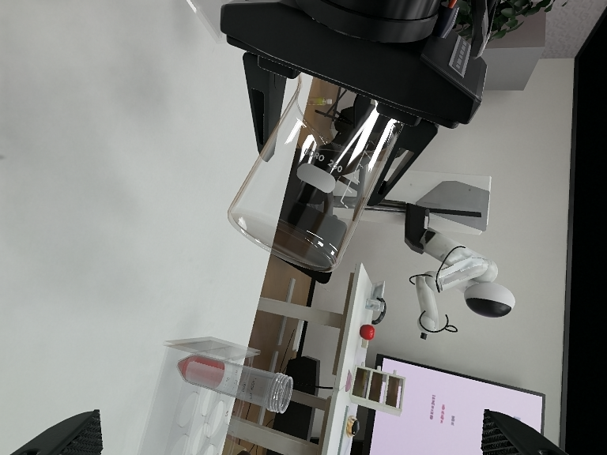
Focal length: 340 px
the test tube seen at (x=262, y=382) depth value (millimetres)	289
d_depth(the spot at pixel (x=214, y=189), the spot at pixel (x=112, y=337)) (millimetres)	103
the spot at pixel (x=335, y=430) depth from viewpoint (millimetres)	1498
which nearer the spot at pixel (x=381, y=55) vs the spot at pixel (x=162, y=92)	spot at pixel (x=381, y=55)
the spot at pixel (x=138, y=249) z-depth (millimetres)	270
